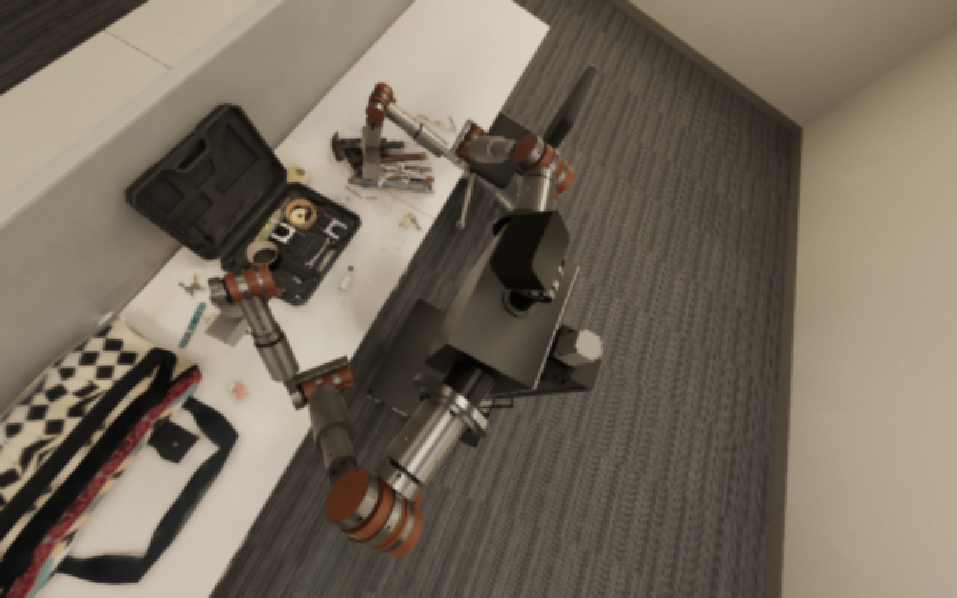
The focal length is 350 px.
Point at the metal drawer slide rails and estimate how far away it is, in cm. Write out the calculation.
Position in the image: (417, 186)
Edges: (354, 181), (432, 188)
Span in pixels = √((432 − 354)² + (188 − 181)²) = 78 px
Real span ≈ 28.0 cm
Depth = focal length × real span / span in pixels = 350 × 28.0 / 78 = 125.6 cm
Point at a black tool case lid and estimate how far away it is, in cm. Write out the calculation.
Position in the image: (235, 180)
Edges: (164, 230), (264, 139)
Span in pixels = √((264 − 164)² + (230 − 139)²) = 135 px
Real span ≈ 36.9 cm
Depth = focal length × real span / span in pixels = 350 × 36.9 / 135 = 95.7 cm
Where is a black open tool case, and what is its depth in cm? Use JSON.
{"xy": [299, 244], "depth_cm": 114.3}
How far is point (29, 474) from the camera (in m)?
0.751
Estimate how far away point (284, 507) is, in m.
1.548
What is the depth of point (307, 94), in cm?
126.7
